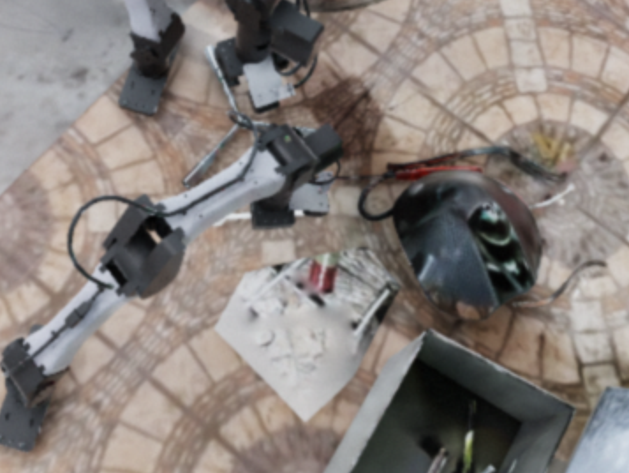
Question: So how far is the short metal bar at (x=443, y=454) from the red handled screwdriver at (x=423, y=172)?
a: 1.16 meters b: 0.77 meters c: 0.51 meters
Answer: c

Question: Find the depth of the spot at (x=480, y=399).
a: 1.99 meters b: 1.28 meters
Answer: b

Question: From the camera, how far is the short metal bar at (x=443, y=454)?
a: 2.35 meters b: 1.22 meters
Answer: b

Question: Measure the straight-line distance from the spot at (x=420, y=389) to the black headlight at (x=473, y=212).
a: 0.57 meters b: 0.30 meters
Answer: b

